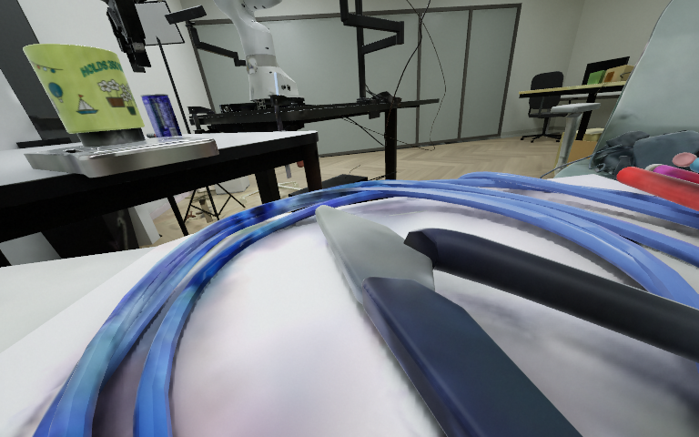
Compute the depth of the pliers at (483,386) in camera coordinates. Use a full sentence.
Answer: Relative to the camera, the pliers at (483,386) sit at a depth of 4.1 centimeters.
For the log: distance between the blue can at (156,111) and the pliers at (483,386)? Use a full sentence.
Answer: The distance of the blue can at (156,111) from the pliers at (483,386) is about 72.5 centimeters.
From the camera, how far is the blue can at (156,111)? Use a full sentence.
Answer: The camera sees the blue can at (156,111) at a depth of 53.8 centimeters.
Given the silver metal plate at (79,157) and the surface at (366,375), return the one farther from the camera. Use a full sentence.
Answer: Comparing the silver metal plate at (79,157) with the surface at (366,375), the object at greater depth is the silver metal plate at (79,157).
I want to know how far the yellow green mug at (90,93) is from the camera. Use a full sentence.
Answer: In camera coordinates, the yellow green mug at (90,93) has a depth of 30.3 centimeters.
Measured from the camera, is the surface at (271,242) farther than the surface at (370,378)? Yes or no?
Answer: yes
